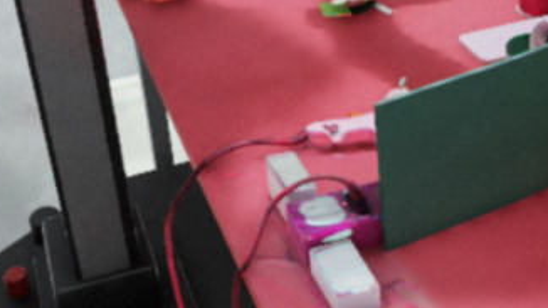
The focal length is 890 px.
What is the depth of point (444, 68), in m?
1.069
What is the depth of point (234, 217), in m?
0.863
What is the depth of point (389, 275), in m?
0.778
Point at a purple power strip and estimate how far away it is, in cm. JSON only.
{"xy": [363, 233], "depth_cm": 79.4}
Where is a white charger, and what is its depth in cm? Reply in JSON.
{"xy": [345, 286], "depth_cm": 73.2}
